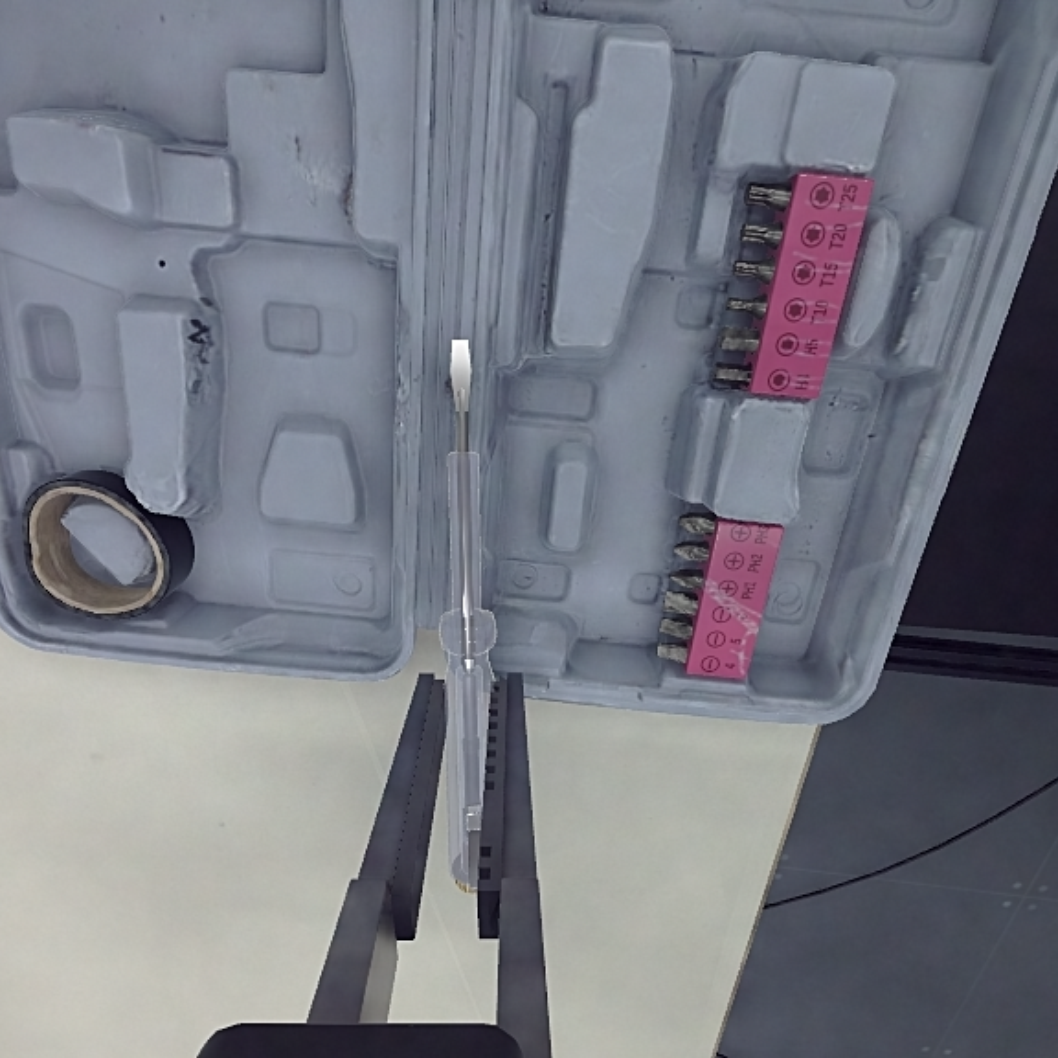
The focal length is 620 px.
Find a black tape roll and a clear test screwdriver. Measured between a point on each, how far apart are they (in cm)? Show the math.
Black tape roll: at (54, 575), depth ≈ 17.8 cm
Clear test screwdriver: at (461, 708), depth ≈ 14.1 cm
Difference in the image plane ≈ 12.3 cm
Depth difference = 17.8 - 14.1 = 3.7 cm
Distance = √(difference in the image plane² + depth difference²) = √(12.3² + 3.7²) = 12.8 cm
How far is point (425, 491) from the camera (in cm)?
15.6
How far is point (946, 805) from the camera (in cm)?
111.8
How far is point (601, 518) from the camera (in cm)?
17.5
